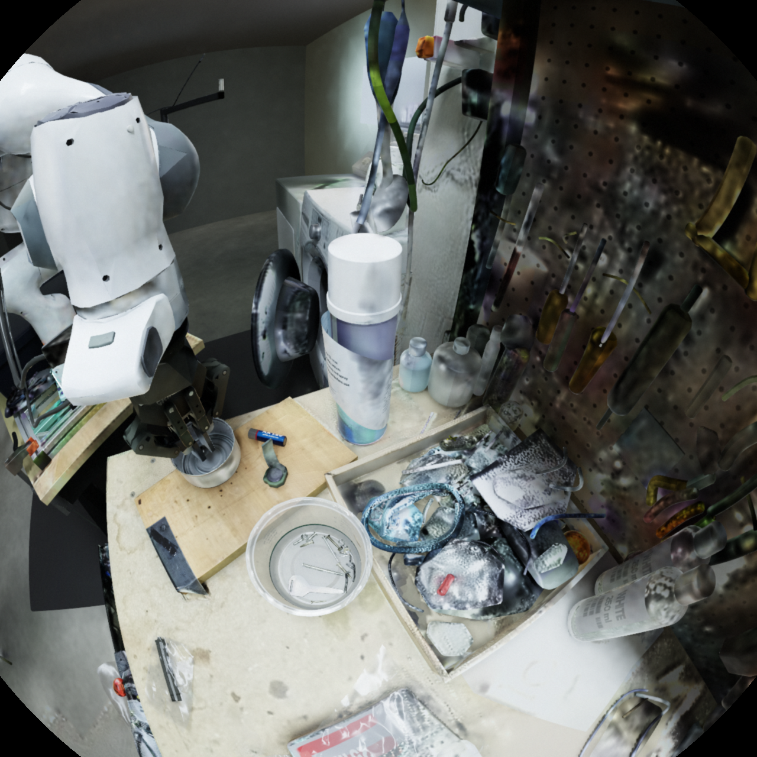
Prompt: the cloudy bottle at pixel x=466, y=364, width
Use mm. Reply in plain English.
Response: 68 mm wide.

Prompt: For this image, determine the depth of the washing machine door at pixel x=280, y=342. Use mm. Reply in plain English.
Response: It's about 1097 mm away.

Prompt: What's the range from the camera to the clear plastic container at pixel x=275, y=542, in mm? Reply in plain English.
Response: Roughly 314 mm.

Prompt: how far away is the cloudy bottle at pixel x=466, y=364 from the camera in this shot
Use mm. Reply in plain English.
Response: Looks like 431 mm.

